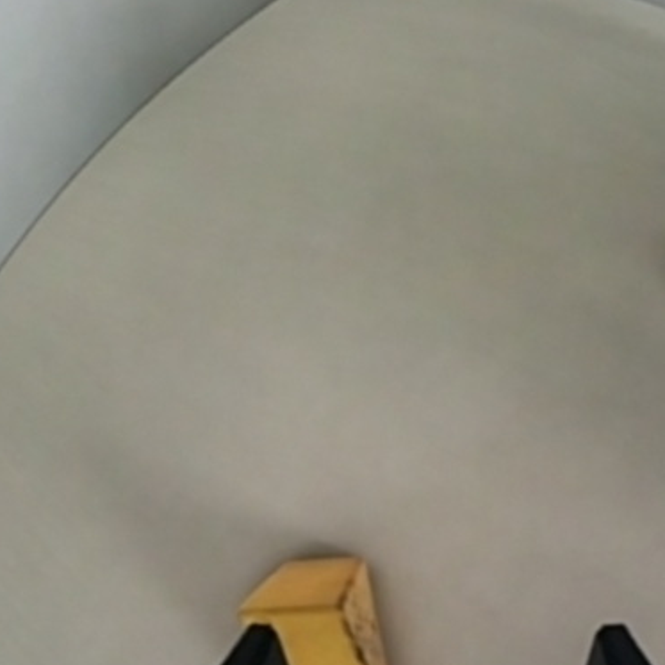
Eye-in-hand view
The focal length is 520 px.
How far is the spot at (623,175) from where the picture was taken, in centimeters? 24.0 cm
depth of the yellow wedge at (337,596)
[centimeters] 13.9 cm
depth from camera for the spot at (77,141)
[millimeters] 333 mm
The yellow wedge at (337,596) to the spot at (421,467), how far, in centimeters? 6.7 cm
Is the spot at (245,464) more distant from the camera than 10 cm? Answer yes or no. yes
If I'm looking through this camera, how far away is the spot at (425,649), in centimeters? 15.8 cm
